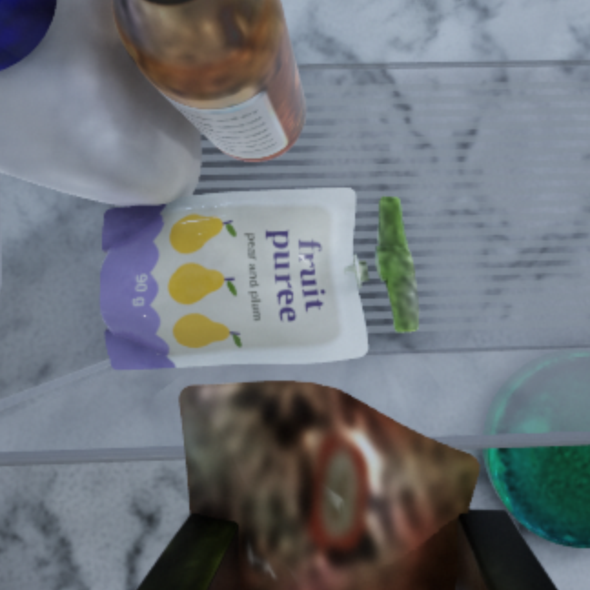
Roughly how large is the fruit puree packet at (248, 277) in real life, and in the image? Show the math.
Physical size ≈ 10.9 cm
Edges: (100, 283), (367, 273)
Apparent size = √((367 - 100)² + (283 - 273)²) = 267 px
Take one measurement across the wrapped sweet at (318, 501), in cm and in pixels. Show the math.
Physical size ≈ 3.6 cm
Edges: (189, 501), (471, 501)
Apparent size = 471 - 189 = 282 px
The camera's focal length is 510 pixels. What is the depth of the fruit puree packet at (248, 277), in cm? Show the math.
Depth = focal length × physical size / apparent size = 510 × 10.9 / 267 = 20.8 cm
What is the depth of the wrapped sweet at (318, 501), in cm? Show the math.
Depth = focal length × physical size / apparent size = 510 × 3.6 / 282 = 6.5 cm
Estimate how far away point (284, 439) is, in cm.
6.3
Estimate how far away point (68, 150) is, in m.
0.136
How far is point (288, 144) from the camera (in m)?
0.228
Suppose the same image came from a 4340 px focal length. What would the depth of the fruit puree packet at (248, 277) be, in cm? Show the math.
Depth = focal length × physical size / apparent size = 4340 × 10.9 / 267 = 177.2 cm
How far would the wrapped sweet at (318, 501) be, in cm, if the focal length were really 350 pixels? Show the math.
Depth = focal length × physical size / apparent size = 350 × 3.6 / 282 = 4.5 cm
